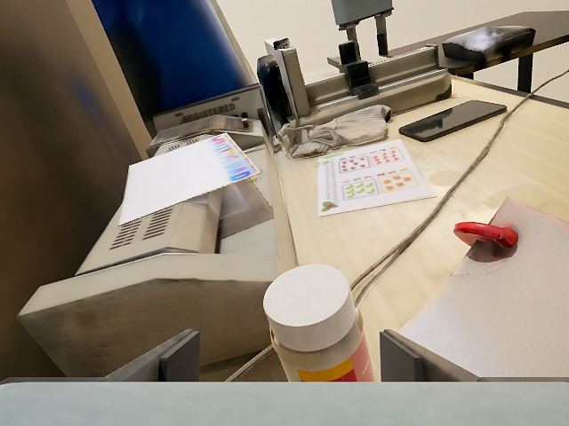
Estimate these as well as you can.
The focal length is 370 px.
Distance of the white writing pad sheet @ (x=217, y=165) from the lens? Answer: 17.3 in
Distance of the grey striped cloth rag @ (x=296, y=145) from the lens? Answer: 28.3 in
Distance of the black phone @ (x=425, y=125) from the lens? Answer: 25.6 in
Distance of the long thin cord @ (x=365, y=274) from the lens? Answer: 13.9 in
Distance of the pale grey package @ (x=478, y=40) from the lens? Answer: 35.6 in
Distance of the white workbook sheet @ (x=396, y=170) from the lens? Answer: 21.5 in
